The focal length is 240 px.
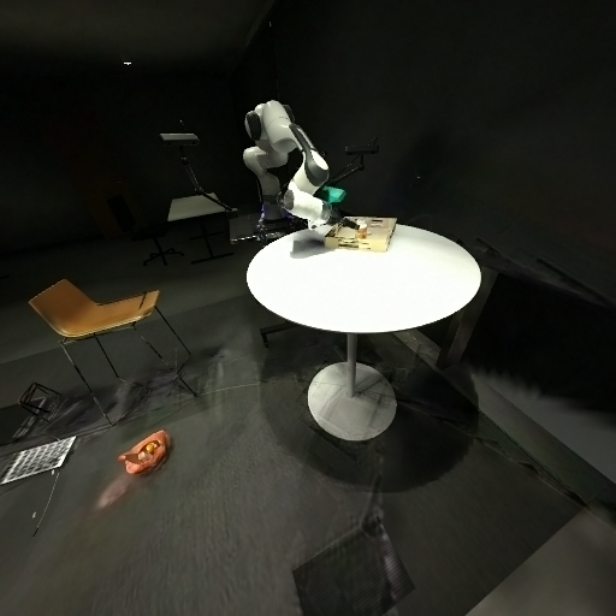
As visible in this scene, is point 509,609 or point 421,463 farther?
point 421,463

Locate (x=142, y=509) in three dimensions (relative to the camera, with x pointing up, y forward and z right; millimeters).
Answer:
(-1039, 1214, -853)

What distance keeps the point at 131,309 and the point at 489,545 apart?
217.9cm

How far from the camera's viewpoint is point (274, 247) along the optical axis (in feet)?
3.808

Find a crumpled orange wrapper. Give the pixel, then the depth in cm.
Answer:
(132, 457), 127.9 cm

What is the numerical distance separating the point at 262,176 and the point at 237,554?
189.4cm

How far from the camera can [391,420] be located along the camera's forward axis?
57.78 inches

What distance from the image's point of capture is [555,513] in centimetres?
107.7

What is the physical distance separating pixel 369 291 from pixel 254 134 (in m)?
0.850

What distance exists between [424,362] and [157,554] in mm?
1885

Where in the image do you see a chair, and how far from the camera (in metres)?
[63,315], 1.277 metres

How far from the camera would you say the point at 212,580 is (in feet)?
3.269

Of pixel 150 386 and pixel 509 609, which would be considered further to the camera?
pixel 150 386

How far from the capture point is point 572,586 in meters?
0.901

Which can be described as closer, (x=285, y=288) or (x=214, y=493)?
(x=285, y=288)

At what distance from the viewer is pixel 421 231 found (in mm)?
1156

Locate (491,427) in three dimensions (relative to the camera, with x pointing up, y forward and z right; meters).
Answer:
(-0.710, 1.395, 1.087)

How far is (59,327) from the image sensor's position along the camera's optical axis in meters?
1.200

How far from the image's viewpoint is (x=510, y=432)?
135.5cm
